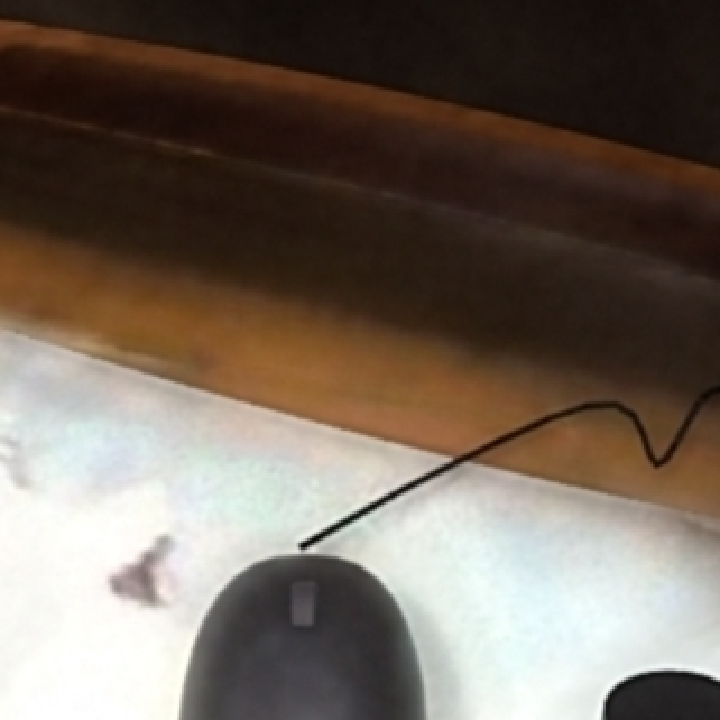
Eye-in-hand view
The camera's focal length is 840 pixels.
Q1. Between pixel column 696, row 676 and pixel column 709, row 28, which is nearer the lens?
A1. pixel column 696, row 676

Q2. Between pixel column 263, row 633 and pixel column 494, row 70, which is nearer the lens?
A2. pixel column 263, row 633

Q3. Between pixel column 608, row 131 and pixel column 617, row 5, which is nearer the lens?
A3. pixel column 617, row 5

Q4. Compute the depth of pixel column 523, row 70 in camera coordinates. Report lengths in mm. Leave out the unit.
A4. 344

Q5. Pixel column 709, row 28 to pixel column 617, row 5, how far in mm? Leave out the unit.
A5. 39

Q6. What is the distance between pixel column 523, row 70 and pixel column 608, row 131, measured point to point in mm? Leave out the unit.
A6. 47

